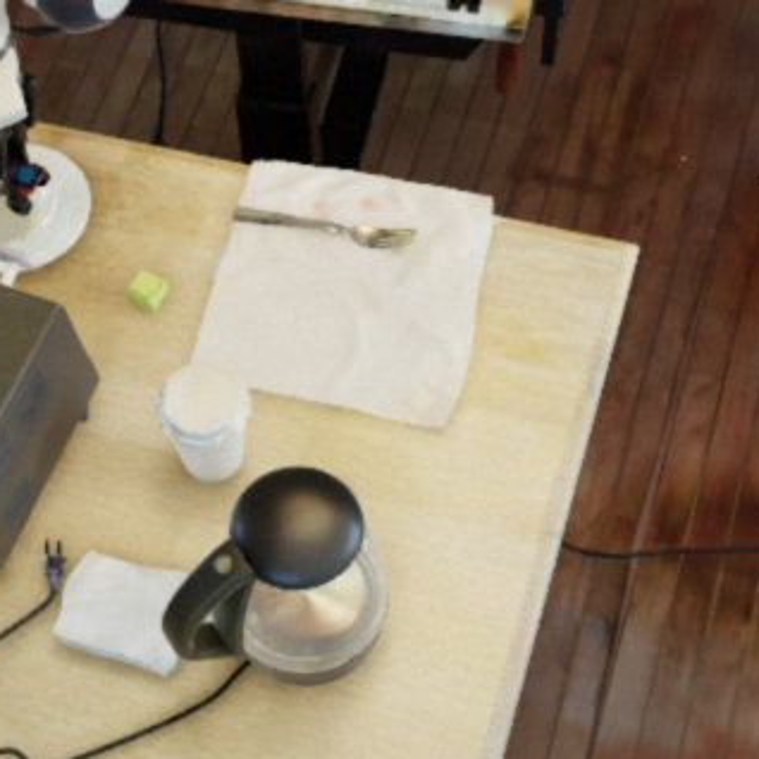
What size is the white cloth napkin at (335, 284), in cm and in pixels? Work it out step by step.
Real size: about 27.8 cm
Edge pixels: (217, 258), (474, 316)
Size in pixels = sqrt((474 - 217)^2 + (316 - 258)^2) = 263 px
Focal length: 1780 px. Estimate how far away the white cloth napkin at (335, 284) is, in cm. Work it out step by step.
Distance = focal length * real size / size in pixels = 1780 * 27.8 / 263 = 188.2 cm
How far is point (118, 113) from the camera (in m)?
3.18
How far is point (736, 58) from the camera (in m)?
3.05
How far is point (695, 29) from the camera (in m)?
3.10
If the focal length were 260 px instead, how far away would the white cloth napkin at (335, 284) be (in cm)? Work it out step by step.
Distance = focal length * real size / size in pixels = 260 * 27.8 / 263 = 27.5 cm
